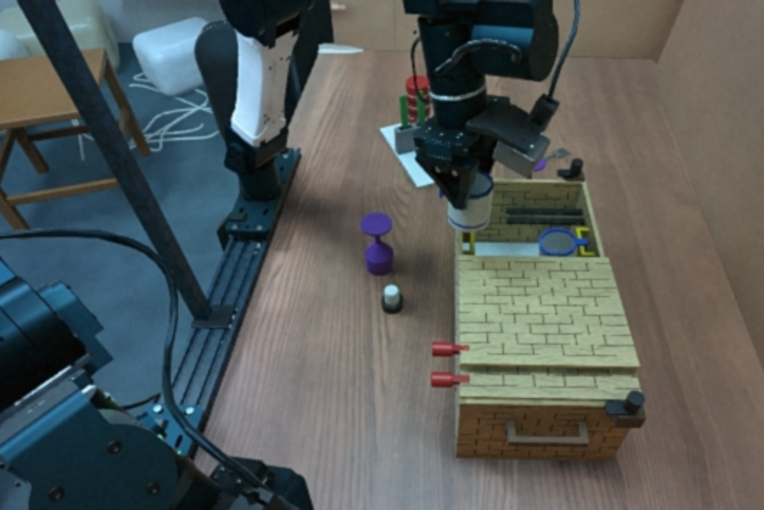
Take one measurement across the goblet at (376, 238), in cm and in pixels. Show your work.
True span ≈ 10.0 cm
Edges: (375, 212), (379, 275)
Apparent span = √((379 - 375)² + (275 - 212)²) = 63 px
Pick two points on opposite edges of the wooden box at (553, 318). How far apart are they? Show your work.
True span ≈ 22.8 cm
Edges: (432, 349), (621, 302)
Apparent span = √((621 - 432)² + (349 - 302)²) = 195 px
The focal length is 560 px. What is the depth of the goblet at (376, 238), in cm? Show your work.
Depth = focal length · true span / apparent span = 560 · 10.0 / 63 = 88.9 cm
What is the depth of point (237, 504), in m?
0.295
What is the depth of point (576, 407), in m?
0.574
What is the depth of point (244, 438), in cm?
68.6
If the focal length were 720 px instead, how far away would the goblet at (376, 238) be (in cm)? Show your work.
Depth = focal length · true span / apparent span = 720 · 10.0 / 63 = 114.3 cm
